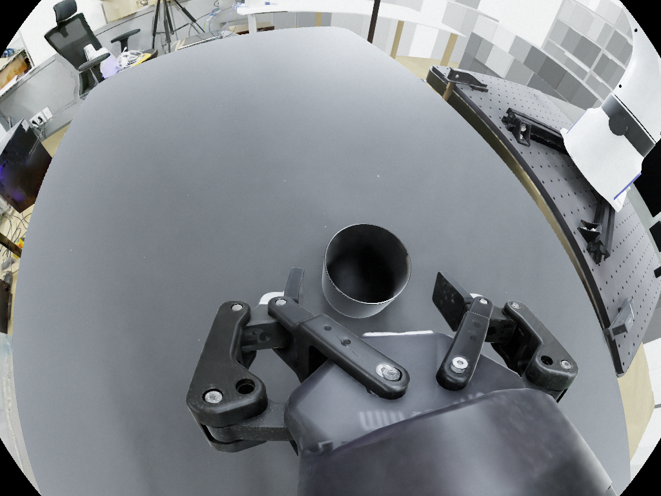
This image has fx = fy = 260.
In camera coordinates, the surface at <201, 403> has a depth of 0.057 m.
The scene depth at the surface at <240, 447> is 0.065 m.
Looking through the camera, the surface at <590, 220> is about 0.278 m away.
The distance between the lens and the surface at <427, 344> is 0.090 m.
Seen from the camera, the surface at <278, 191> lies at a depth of 0.241 m.
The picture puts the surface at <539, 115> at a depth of 0.419 m.
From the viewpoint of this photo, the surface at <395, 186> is 0.257 m away.
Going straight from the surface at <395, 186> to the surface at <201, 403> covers 0.247 m.
